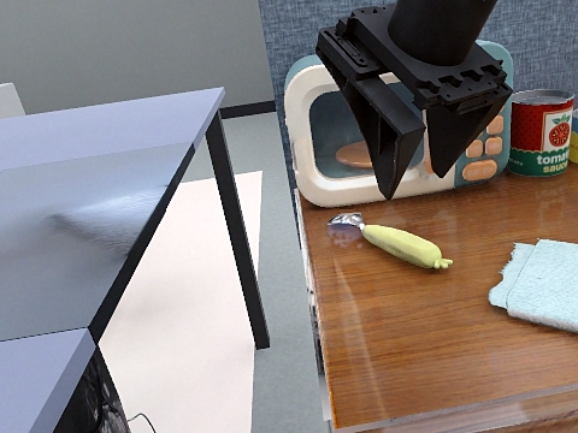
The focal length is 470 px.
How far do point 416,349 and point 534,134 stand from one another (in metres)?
0.32

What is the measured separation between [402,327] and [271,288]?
135.0 cm

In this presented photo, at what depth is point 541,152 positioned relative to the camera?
1.632 feet

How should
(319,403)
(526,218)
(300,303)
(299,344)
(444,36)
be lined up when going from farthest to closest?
1. (300,303)
2. (299,344)
3. (319,403)
4. (526,218)
5. (444,36)

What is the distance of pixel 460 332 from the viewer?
1.013 ft

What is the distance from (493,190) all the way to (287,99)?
0.790 ft

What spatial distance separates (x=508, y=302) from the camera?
0.31 metres

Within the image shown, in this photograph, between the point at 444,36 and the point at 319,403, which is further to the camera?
the point at 319,403

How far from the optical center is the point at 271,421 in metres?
1.13

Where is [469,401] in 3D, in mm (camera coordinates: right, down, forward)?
(100, 103, 258)

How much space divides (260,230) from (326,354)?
1.78 metres

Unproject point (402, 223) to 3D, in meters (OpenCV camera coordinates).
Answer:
(0.113, 0.007, 0.464)

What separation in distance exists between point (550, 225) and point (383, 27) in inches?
9.57

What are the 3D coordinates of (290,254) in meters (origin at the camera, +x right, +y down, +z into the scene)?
(0.008, 0.147, 1.850)

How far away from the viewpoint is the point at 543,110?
18.85 inches

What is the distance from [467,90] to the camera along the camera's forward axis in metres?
0.29

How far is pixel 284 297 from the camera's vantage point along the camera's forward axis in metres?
1.59

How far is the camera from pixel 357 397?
10.83 inches

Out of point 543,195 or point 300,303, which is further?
point 300,303

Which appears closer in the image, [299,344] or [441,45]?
[441,45]

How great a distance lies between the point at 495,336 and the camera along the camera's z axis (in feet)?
0.98

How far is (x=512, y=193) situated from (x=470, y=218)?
0.07m

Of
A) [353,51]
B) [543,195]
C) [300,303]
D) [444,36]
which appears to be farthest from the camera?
[300,303]
